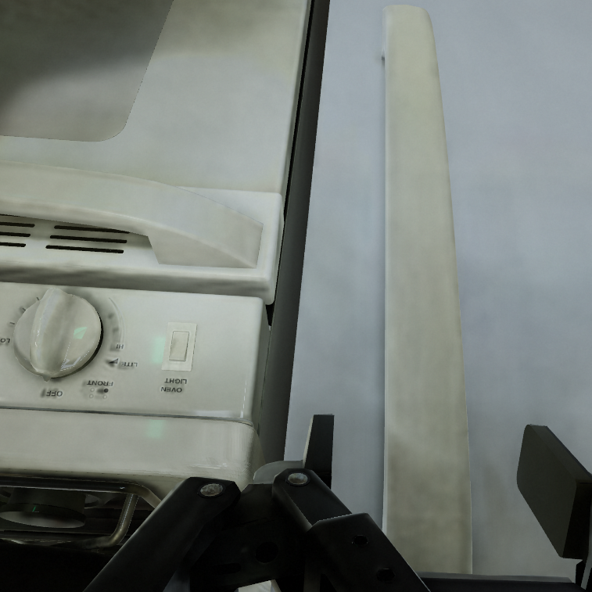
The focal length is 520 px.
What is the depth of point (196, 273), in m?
0.339
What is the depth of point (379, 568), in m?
0.083
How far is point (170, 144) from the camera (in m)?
0.400
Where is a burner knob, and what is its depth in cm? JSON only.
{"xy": [52, 343], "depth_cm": 29.5}
